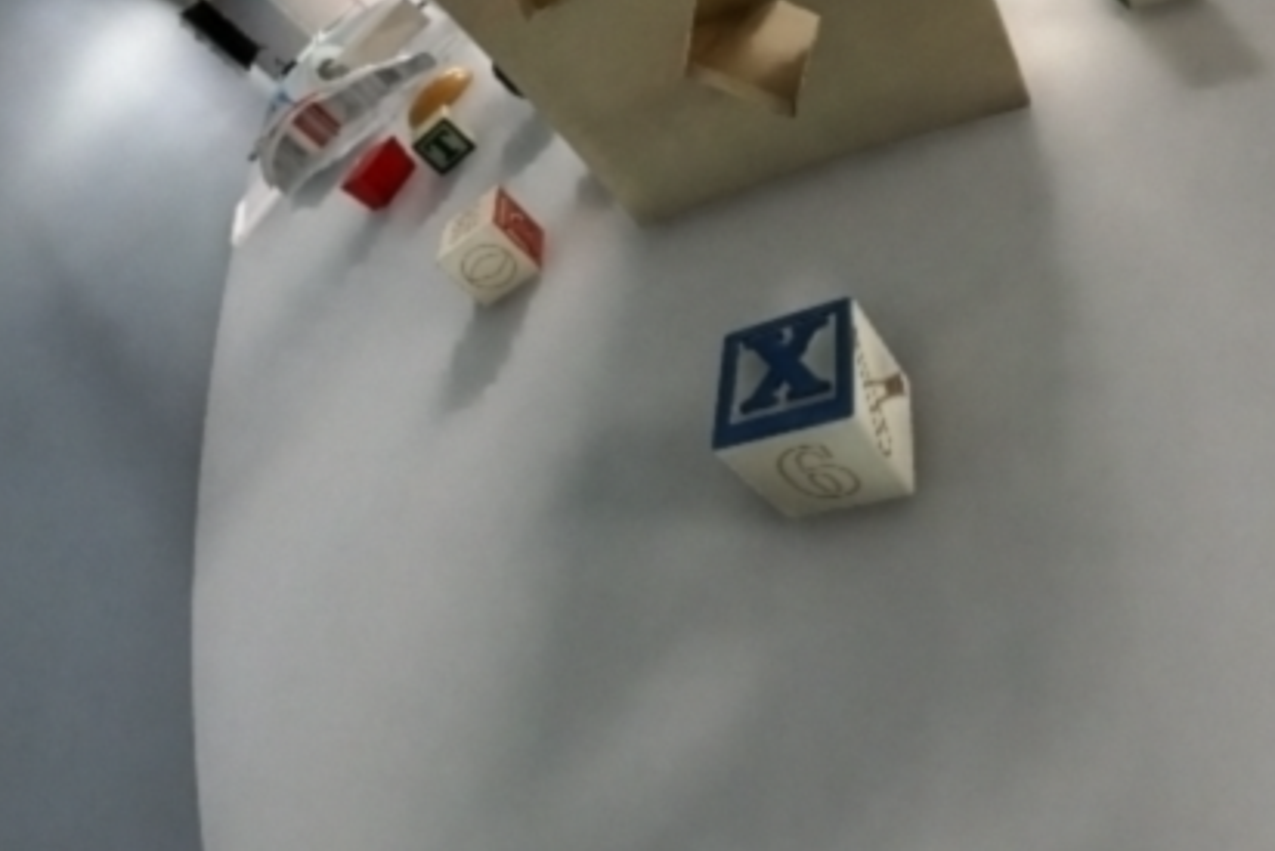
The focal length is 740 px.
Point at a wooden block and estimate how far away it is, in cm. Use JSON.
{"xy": [834, 428], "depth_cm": 12.7}
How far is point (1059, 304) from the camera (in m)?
0.142
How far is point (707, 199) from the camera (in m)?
0.233
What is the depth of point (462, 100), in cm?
51.2
